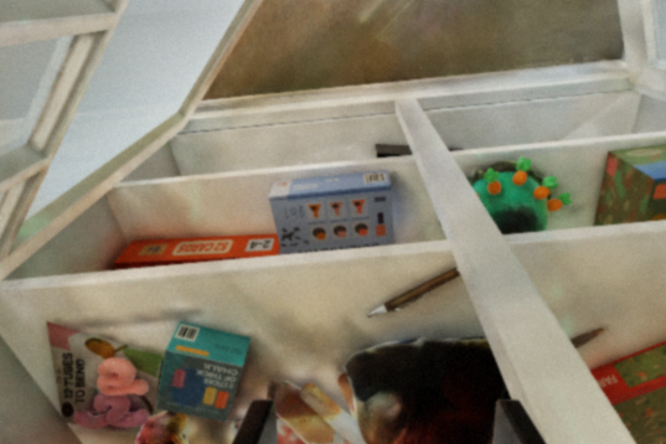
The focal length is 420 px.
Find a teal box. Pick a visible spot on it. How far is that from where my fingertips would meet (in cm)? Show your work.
Where the fingertips would meet: at (383, 410), depth ≈ 14.6 cm
Teal box: at (213, 364), depth ≈ 45.7 cm
Forward = object depth − fingertip depth = 45.7 − 14.6 = 31.1 cm
Right of the fingertips ≈ -17.2 cm
Down from the fingertips ≈ 6.2 cm
Total distance = √(forward² + right² + down²) = √(31.1² + (-17.2)² + 6.2²) = 36.1 cm
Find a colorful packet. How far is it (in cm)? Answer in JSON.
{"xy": [92, 388], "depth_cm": 53.0}
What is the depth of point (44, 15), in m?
0.228
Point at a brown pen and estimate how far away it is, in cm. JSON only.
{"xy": [444, 279], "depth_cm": 45.1}
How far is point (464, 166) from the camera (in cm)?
69.9
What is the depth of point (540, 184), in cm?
69.9
